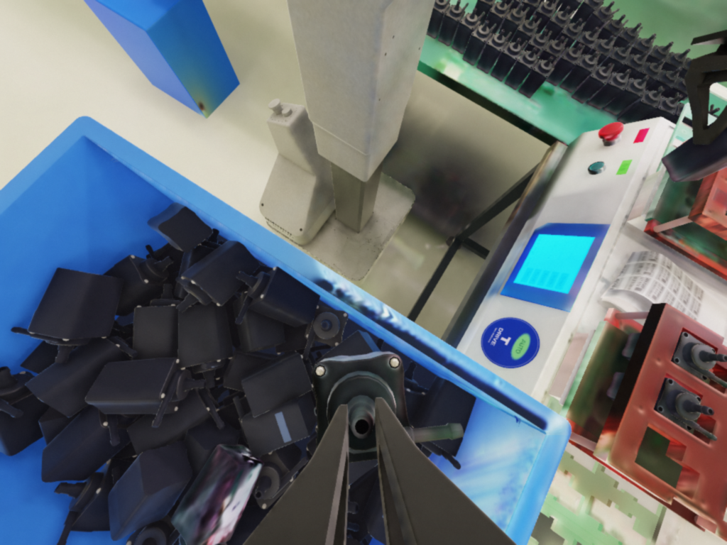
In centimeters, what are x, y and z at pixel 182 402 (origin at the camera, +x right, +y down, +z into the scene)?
(-19.0, 13.6, 27.4)

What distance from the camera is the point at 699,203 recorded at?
0.36 meters

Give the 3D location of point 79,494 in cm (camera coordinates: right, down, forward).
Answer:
(-27.1, 21.3, 25.0)

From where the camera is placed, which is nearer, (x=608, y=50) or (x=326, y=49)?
(x=326, y=49)

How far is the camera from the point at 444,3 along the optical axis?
2.157 feet

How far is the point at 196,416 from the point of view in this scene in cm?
26.8

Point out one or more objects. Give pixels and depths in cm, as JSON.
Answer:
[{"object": "black boxy component", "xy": [280, 424], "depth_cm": 26.4}]

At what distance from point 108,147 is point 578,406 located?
58.6 cm

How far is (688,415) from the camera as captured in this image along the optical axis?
0.28m

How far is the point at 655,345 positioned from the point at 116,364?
0.58m

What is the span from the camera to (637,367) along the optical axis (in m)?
0.30

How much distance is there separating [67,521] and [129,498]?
0.254 ft

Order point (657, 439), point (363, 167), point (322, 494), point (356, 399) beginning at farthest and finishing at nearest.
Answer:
point (363, 167) > point (657, 439) > point (356, 399) > point (322, 494)

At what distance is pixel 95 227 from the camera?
26.5cm

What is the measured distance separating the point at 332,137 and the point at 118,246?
457 mm

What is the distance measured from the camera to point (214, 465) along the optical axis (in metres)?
0.24

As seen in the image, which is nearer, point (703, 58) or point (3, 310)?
point (3, 310)

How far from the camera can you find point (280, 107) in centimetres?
77.2
